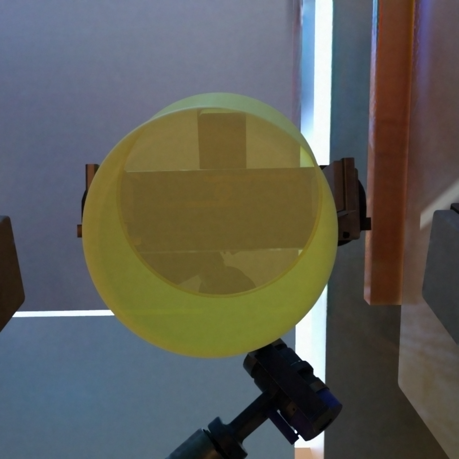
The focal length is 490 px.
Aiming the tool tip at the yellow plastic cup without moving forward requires 0.7 cm left and 0.1 cm up.
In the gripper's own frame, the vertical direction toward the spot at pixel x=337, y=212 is down.
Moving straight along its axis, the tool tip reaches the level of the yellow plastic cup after 1.8 cm.
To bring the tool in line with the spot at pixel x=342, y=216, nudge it right.
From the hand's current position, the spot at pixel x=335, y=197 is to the right.
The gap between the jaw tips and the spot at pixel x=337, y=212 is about 10.3 cm.
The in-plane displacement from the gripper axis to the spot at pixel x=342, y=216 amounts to 6.0 cm right and 5.0 cm down.
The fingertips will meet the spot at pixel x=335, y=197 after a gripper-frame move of 3.8 cm right, 1.6 cm down and 8.4 cm forward.
